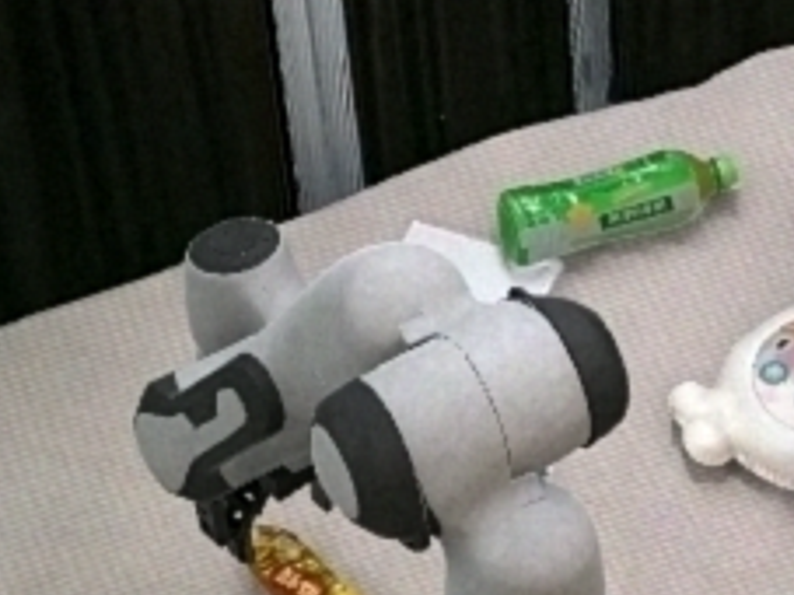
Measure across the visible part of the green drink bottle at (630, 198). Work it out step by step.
True size ≈ 20.3 cm
Edge pixels: (500, 232), (720, 176)
Apparent size = √((720 − 500)² + (232 − 176)²) = 227 px
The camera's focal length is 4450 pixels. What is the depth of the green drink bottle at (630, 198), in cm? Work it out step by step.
Distance from the camera = focal length × true size / apparent size = 4450 × 20.3 / 227 = 398.0 cm
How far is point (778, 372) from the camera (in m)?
3.804
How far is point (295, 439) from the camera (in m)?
3.282
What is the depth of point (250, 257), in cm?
330.2
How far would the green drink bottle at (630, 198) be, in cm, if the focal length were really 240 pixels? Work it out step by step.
Distance from the camera = focal length × true size / apparent size = 240 × 20.3 / 227 = 21.5 cm
